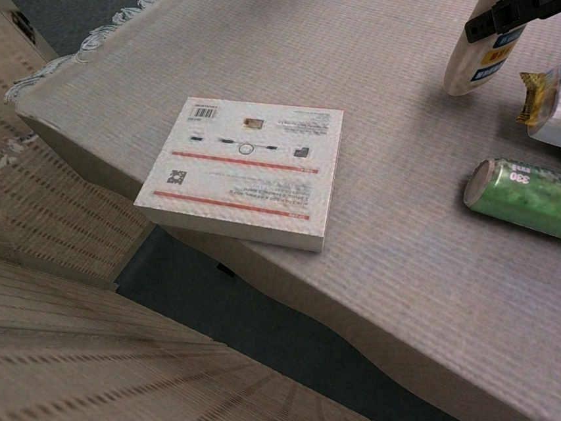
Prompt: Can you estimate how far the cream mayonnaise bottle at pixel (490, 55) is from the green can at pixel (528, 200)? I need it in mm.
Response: 167mm

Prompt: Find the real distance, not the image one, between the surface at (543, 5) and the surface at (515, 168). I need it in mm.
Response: 126mm

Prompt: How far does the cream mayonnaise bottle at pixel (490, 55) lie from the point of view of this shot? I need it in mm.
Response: 305mm

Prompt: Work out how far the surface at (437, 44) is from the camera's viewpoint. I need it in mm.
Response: 440mm

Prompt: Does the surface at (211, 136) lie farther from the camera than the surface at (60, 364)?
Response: yes

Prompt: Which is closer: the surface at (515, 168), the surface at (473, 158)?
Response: the surface at (515, 168)

